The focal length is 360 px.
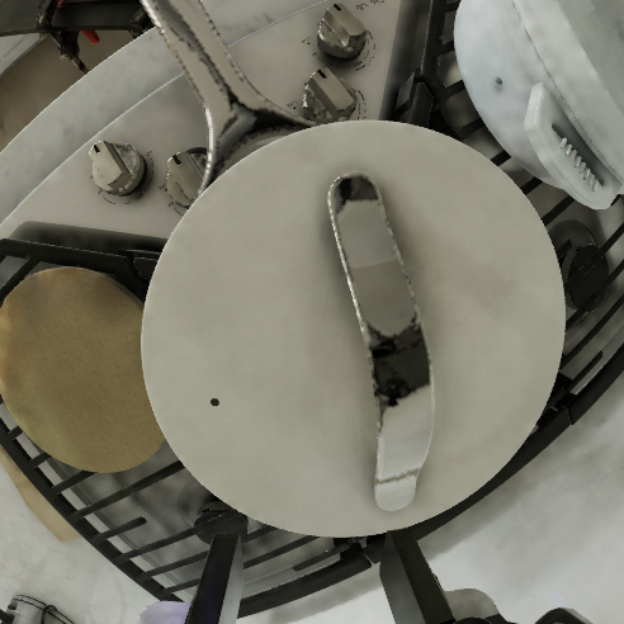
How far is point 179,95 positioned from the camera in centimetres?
25.4

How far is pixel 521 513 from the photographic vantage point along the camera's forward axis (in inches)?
12.90

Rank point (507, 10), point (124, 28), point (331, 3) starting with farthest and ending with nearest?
point (124, 28) > point (331, 3) > point (507, 10)

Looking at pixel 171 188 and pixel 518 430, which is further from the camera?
pixel 171 188

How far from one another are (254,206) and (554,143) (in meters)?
0.171

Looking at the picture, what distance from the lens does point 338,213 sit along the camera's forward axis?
0.419ft

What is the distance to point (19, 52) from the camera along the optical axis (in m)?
0.808

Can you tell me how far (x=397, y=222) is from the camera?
135 mm

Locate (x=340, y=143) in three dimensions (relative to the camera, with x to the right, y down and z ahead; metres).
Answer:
(0.011, -0.063, 0.127)

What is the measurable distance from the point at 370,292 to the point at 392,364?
25mm

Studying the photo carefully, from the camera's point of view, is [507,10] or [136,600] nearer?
[507,10]

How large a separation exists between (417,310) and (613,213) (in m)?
0.431

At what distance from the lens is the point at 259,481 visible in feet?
0.514

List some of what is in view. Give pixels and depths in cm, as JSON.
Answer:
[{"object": "cast iron grate", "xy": [46, 255], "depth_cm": 23.1}, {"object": "round tan disc", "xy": [57, 312], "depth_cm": 22.8}, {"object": "white pot", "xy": [515, 91], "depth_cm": 18.3}, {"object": "cream pot lid", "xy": [294, 357], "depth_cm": 14.3}]

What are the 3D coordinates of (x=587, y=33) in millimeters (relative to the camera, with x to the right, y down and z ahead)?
(176, -167, 132)

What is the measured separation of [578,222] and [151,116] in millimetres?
475

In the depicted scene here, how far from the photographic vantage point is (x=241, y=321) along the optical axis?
13.9 cm

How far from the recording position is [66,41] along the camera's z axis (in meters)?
0.415
